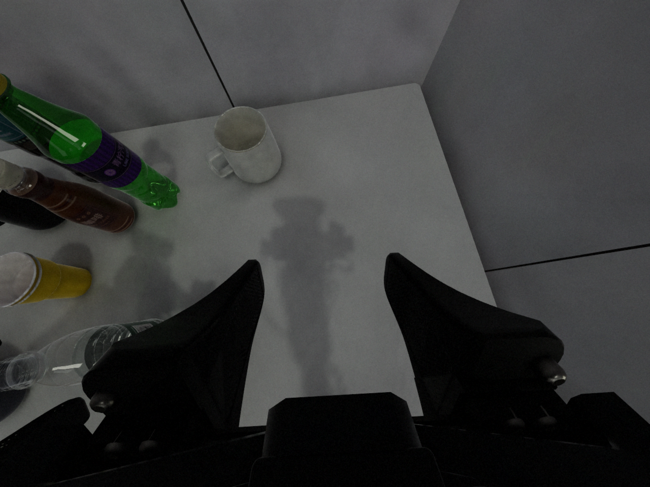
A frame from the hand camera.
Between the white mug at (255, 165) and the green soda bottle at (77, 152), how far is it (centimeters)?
The distance is about 20.1 centimeters.
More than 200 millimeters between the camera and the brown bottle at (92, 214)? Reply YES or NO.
YES
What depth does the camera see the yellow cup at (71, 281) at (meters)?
About 0.350 meters.
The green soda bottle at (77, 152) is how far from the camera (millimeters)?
About 249 millimeters.
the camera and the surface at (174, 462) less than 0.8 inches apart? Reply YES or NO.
NO
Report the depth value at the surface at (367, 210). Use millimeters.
I'd say 408 millimeters.
